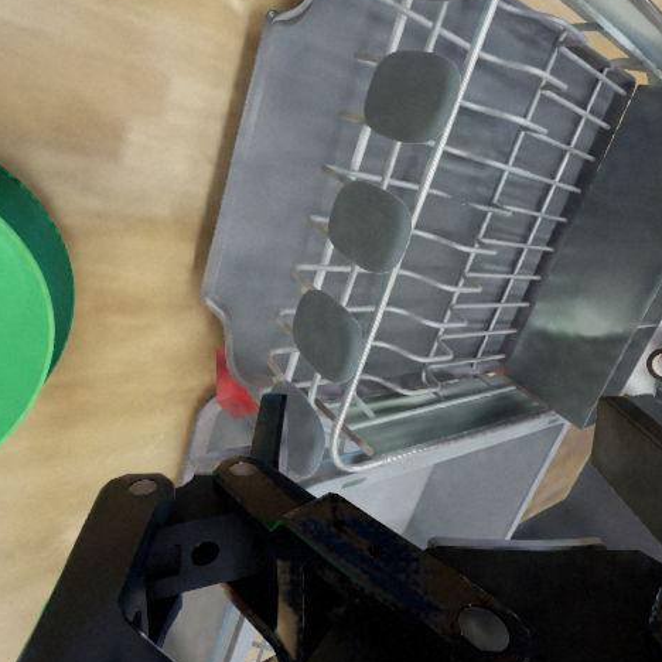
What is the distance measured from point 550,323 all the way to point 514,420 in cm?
11.0

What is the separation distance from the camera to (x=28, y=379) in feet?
0.784

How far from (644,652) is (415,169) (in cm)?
35.5

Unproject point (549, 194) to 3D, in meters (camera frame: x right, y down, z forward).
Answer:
(0.197, -0.124, 0.487)

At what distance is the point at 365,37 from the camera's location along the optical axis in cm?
31.5

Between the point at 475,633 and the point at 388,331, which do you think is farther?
the point at 388,331

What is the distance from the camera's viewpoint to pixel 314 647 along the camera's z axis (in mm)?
95

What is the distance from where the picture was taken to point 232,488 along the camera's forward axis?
10.3 cm

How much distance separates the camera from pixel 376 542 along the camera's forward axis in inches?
3.28

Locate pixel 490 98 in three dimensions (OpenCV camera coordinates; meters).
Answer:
(0.119, -0.174, 0.398)

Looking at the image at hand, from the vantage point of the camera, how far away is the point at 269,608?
104 millimetres

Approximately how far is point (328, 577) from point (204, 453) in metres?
0.357

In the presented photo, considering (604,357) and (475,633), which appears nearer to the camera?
(475,633)

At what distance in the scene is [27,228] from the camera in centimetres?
26.8

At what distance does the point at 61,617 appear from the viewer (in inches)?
2.94

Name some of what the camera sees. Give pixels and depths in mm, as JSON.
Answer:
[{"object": "grey dish rack", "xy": [376, 212], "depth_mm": 249}, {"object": "cutlery caddy", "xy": [655, 144], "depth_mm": 455}]

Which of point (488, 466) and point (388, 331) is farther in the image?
point (488, 466)
